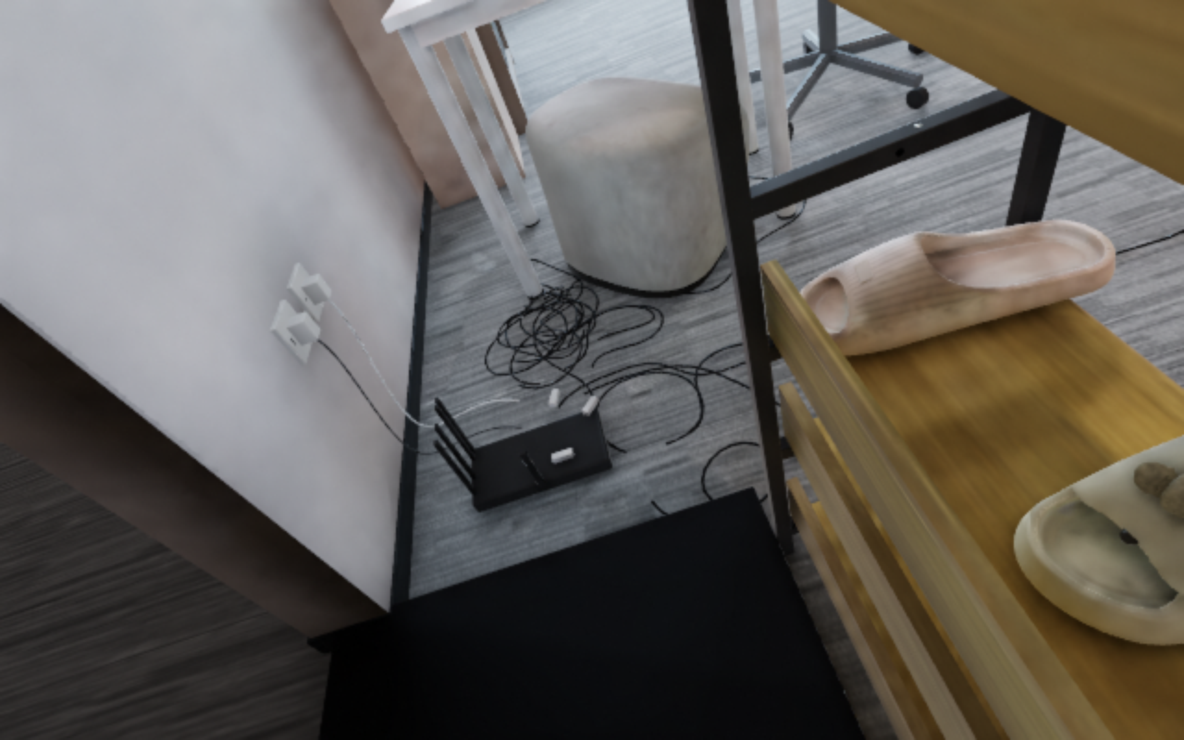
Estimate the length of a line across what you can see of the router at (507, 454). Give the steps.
True span ≈ 31.5 cm
Opposite edges: (442, 455), (610, 453)
Span in the image = √((610 - 442)² + (455 - 453)²) = 168 px
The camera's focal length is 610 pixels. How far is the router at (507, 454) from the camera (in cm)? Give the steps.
Distance = focal length · true span / span in the image = 610 · 31.5 / 168 = 114.4 cm
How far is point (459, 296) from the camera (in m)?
1.79
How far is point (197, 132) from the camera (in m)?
0.99
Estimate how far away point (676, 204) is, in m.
1.29
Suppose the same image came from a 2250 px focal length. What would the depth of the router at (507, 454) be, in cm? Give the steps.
Distance = focal length · true span / span in the image = 2250 · 31.5 / 168 = 421.9 cm
